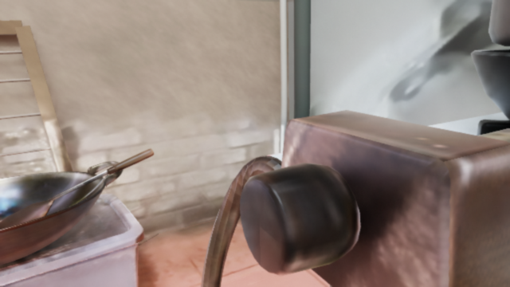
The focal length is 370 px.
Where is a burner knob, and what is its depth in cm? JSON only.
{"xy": [294, 206], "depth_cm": 11.7}
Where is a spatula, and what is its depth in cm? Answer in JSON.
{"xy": [29, 213], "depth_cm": 89.0}
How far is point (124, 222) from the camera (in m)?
0.962
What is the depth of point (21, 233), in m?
0.686
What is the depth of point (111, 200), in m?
1.093
